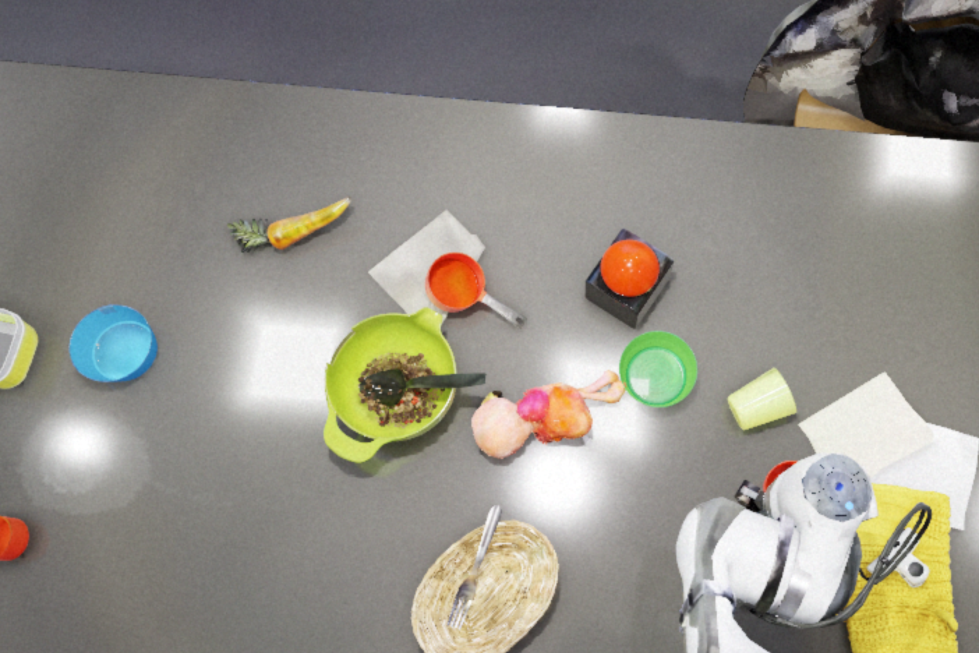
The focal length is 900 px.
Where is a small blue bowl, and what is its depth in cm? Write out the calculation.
Location: (112, 342)
Edges: (69, 343), (155, 343)
Apparent size = 155 - 69 = 86 px
Real size: about 12.4 cm
Depth = focal length * real size / apparent size = 900 * 12.4 / 86 = 129.8 cm
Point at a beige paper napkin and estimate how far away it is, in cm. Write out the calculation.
Location: (868, 420)
Edges: (845, 395), (887, 464)
Apparent size = sqrt((887 - 845)^2 + (464 - 395)^2) = 81 px
Real size: about 12.3 cm
Depth = focal length * real size / apparent size = 900 * 12.3 / 81 = 136.7 cm
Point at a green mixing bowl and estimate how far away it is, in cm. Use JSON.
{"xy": [441, 360], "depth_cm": 136.5}
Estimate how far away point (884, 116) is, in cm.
170.4
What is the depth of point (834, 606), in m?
0.913
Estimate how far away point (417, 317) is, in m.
1.327
